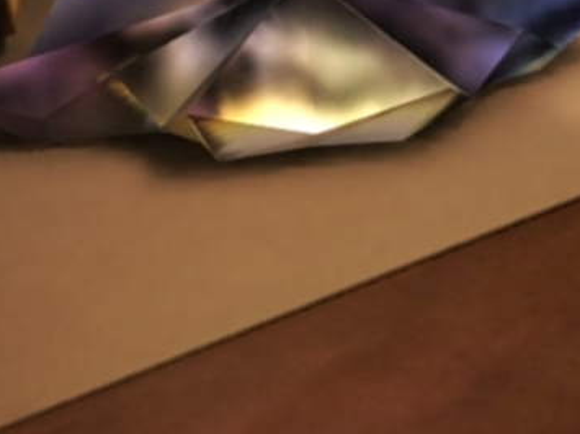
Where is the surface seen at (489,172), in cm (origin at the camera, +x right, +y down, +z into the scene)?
(2.7, -0.6, 54.7)

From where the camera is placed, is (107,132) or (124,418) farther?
(107,132)

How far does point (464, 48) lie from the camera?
553mm

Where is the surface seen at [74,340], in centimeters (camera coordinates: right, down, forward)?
(-2.7, 1.6, 51.0)

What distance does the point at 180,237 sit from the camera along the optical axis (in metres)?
0.53

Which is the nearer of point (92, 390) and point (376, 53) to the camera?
point (92, 390)

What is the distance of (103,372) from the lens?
1.655 feet

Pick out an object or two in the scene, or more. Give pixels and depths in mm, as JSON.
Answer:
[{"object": "folded paper ornament", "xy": [218, 77], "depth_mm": 537}]

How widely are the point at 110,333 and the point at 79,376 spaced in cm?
1.0

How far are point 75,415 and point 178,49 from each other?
6.6 centimetres

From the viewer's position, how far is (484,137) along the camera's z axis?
1.818 ft

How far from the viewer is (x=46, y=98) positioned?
0.54 meters

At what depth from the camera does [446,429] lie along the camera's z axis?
0.50 metres

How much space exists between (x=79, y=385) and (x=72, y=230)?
3.5 centimetres

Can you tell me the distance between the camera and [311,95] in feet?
1.78

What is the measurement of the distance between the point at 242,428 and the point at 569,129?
84 millimetres

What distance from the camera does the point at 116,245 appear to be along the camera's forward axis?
52.9 cm
